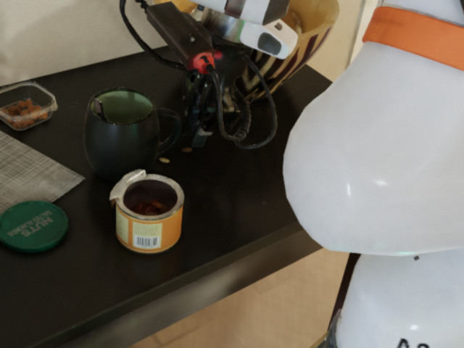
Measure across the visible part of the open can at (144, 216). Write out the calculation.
True size ≈ 10.4 cm
Opposite edges: (141, 253), (149, 174)
Size in pixels = √((149 - 141)² + (253 - 174)²) = 79 px
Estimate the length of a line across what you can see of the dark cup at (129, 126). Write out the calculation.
True size ≈ 12.8 cm
Opposite edges: (99, 175), (149, 95)
Size in pixels = √((149 - 99)² + (175 - 95)²) = 94 px
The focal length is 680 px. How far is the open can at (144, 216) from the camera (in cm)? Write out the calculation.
Distance from the camera = focal length · true size / size in pixels = 680 · 10.4 / 79 = 89.5 cm
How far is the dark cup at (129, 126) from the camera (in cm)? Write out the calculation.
Distance from the camera = focal length · true size / size in pixels = 680 · 12.8 / 94 = 92.6 cm
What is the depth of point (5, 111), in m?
1.045
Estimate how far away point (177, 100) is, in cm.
113.9
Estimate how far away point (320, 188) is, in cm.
38.5
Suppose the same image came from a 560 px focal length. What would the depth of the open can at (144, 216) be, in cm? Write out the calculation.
Distance from the camera = focal length · true size / size in pixels = 560 · 10.4 / 79 = 73.7 cm
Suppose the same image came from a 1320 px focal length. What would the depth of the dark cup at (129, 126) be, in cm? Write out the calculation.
Distance from the camera = focal length · true size / size in pixels = 1320 · 12.8 / 94 = 179.7 cm
